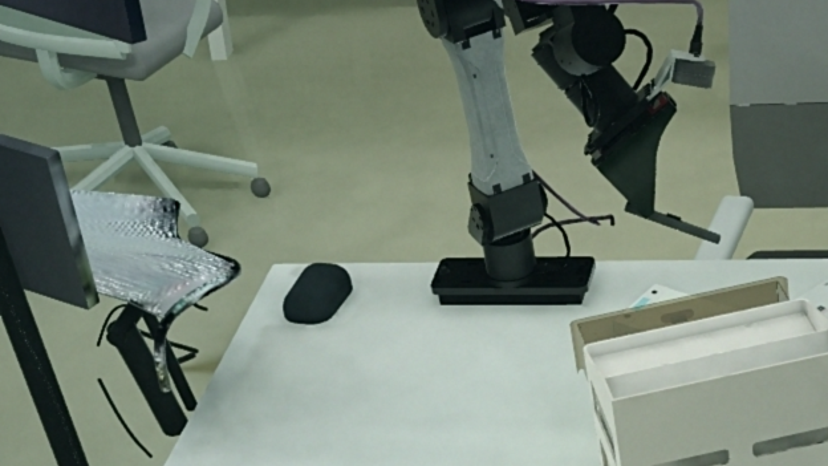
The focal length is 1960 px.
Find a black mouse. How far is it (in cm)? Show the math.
Position in the image: (303, 303)
Edge pixels: (297, 323), (338, 265)
Span in pixels = √((338 - 297)² + (323 - 265)²) = 71 px
Actual span ≈ 9.4 cm
Distance from the camera = focal length × actual span / span in pixels = 1960 × 9.4 / 71 = 259.5 cm
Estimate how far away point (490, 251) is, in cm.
238.2
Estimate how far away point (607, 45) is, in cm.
190.5
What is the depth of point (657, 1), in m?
1.878
